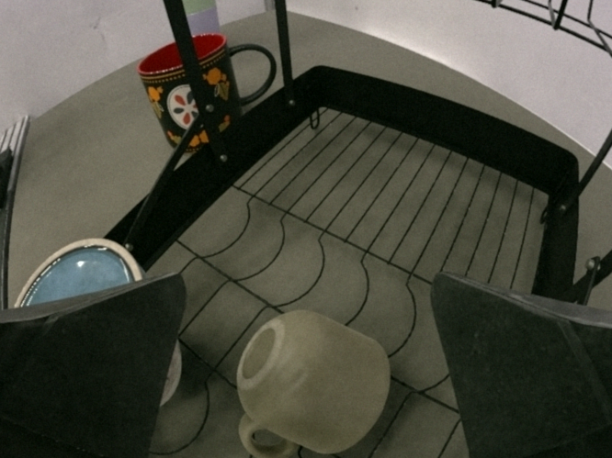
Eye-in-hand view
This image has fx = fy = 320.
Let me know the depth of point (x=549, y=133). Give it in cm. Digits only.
33.8

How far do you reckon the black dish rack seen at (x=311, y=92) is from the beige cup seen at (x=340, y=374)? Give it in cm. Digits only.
28.8

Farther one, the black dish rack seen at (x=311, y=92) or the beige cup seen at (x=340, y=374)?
black dish rack

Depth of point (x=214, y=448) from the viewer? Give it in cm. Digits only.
17.3

